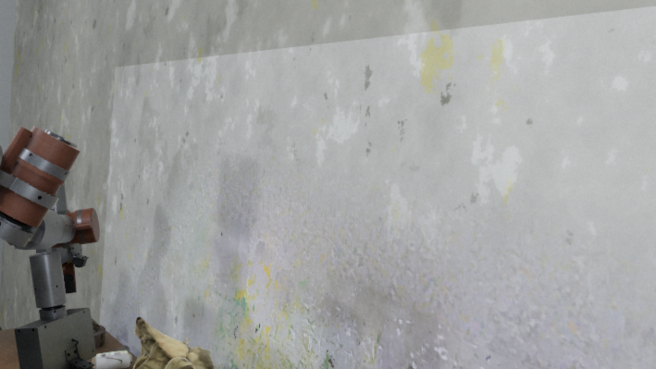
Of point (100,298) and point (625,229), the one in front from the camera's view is point (625,229).
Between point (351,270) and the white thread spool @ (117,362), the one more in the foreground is point (351,270).
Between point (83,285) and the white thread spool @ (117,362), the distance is 0.9 meters.
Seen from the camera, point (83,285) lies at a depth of 2.5 meters.
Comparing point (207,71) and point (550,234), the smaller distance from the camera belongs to point (550,234).
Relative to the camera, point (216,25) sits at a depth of 1.7 meters.
